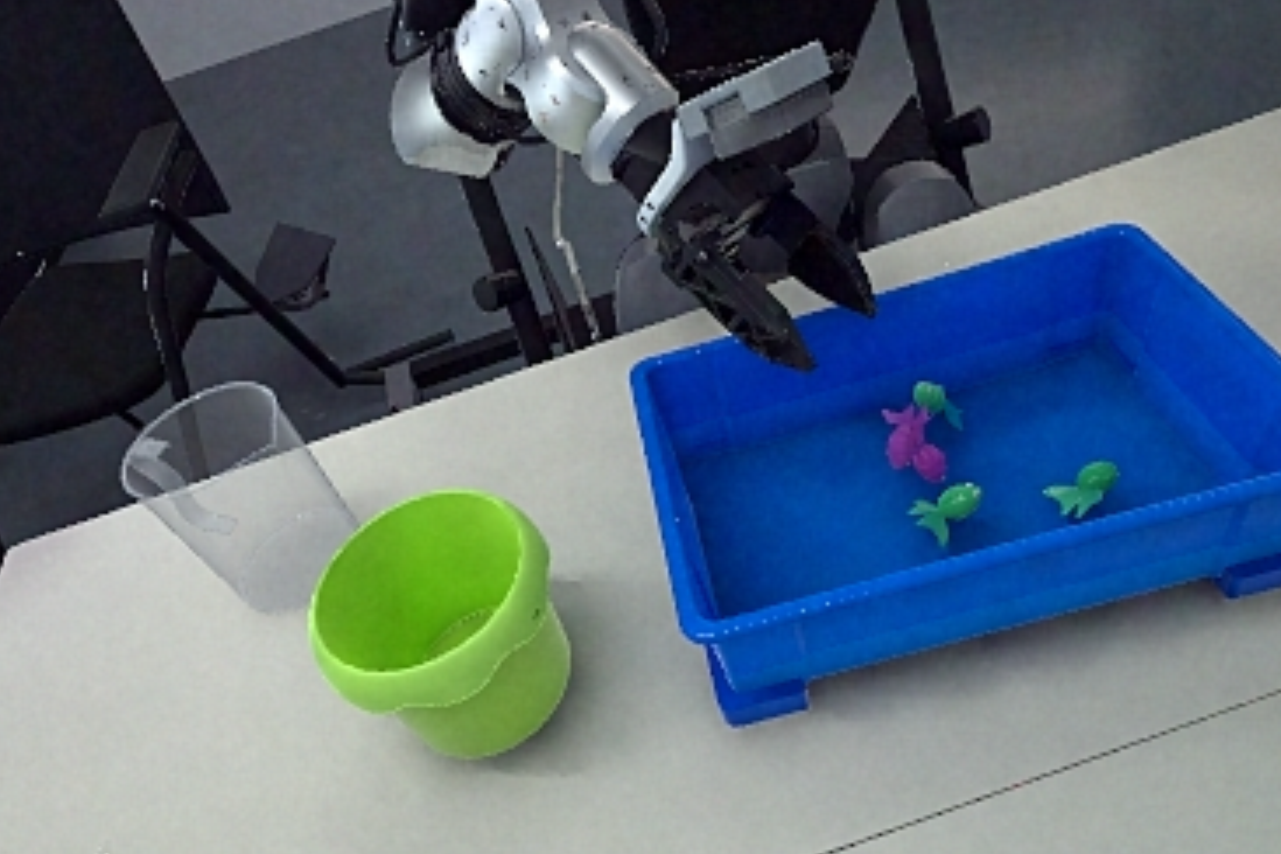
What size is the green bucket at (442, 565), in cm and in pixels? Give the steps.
True size ≈ 13.3 cm
Opposite edges: (336, 550), (566, 679)
Size in the image = √((566 - 336)² + (679 - 550)²) = 264 px
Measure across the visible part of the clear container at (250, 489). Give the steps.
True size ≈ 8.8 cm
Opposite edges: (193, 552), (300, 436)
Size in the image = √((300 - 193)² + (552 - 436)²) = 158 px
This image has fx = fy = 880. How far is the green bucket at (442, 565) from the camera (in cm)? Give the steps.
Distance = focal length · true size / size in the image = 880 · 13.3 / 264 = 44.3 cm
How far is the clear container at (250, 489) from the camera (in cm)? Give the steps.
Distance = focal length · true size / size in the image = 880 · 8.8 / 158 = 49.0 cm
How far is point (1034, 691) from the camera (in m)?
0.405
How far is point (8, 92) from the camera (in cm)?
152.0
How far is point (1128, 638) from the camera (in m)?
0.412
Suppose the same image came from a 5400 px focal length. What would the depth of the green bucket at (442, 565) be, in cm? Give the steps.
Distance = focal length · true size / size in the image = 5400 · 13.3 / 264 = 272.0 cm
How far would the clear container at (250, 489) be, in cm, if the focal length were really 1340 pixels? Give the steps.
Distance = focal length · true size / size in the image = 1340 · 8.8 / 158 = 74.6 cm
